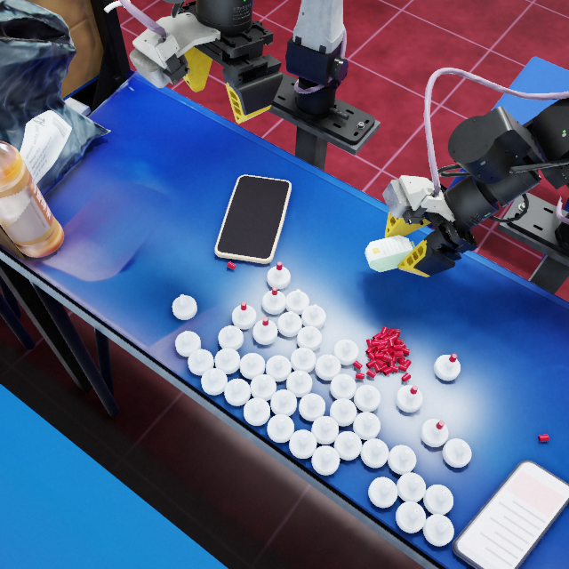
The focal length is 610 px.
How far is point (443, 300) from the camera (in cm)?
84.1
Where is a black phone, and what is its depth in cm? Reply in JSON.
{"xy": [266, 213], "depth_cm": 89.6}
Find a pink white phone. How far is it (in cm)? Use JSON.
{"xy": [530, 517], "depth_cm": 68.1}
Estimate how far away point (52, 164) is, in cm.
88.0
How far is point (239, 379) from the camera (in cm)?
75.5
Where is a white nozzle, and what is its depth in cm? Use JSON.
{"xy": [239, 392], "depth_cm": 74.2}
